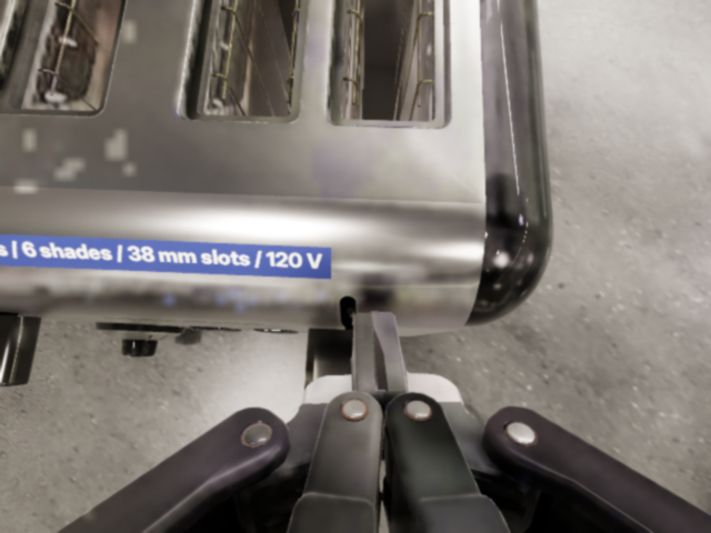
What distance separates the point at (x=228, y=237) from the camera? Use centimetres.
11.4 centimeters
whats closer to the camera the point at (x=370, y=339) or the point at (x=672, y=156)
the point at (x=370, y=339)
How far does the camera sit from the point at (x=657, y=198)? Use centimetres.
31.0 centimeters
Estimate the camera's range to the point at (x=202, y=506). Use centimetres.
5.9 centimeters
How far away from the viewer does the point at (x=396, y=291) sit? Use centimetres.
11.9 centimeters
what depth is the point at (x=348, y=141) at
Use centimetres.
11.8 centimeters
